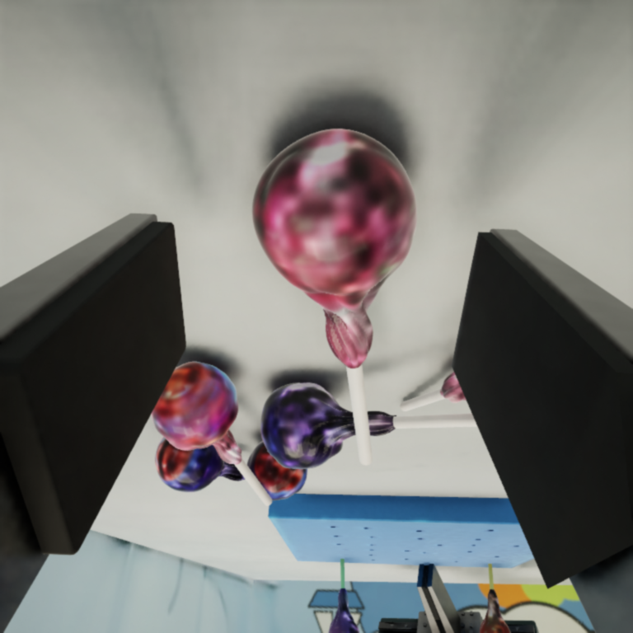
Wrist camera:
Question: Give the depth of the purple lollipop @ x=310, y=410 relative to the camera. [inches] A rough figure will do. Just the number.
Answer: 6

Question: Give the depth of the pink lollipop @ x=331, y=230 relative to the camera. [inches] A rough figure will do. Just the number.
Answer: 3

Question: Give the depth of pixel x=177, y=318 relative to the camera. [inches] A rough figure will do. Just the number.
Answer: 3

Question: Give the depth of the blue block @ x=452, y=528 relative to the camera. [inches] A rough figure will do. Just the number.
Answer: 11

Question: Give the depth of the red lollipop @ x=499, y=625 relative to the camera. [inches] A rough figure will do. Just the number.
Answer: 15

